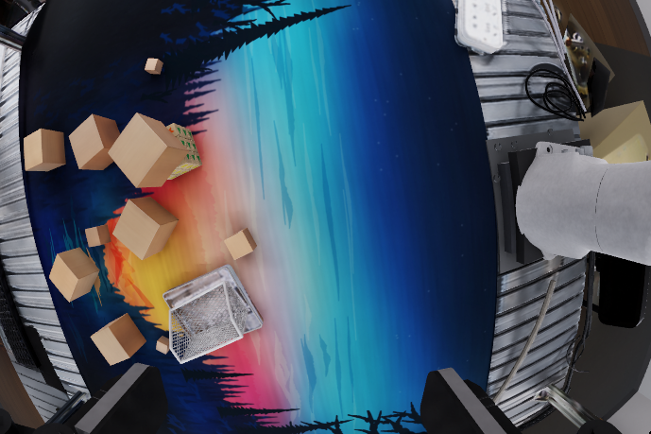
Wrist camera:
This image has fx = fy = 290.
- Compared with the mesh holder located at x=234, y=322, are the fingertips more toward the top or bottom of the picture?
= bottom
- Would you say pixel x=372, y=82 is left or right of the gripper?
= right
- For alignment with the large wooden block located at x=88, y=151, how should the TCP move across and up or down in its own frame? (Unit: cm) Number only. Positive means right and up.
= [-30.8, 11.8]
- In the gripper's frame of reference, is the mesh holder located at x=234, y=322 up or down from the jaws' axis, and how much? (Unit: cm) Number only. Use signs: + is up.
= -9.8
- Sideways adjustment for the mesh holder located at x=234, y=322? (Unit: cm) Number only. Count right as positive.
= -8.0
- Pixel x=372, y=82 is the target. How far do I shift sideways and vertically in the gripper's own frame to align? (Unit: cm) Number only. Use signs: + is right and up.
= [10.1, 21.4]
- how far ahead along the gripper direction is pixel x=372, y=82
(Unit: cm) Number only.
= 30.9
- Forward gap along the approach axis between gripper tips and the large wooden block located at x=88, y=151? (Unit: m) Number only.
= 0.261
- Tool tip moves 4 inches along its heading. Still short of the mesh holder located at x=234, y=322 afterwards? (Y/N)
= Y
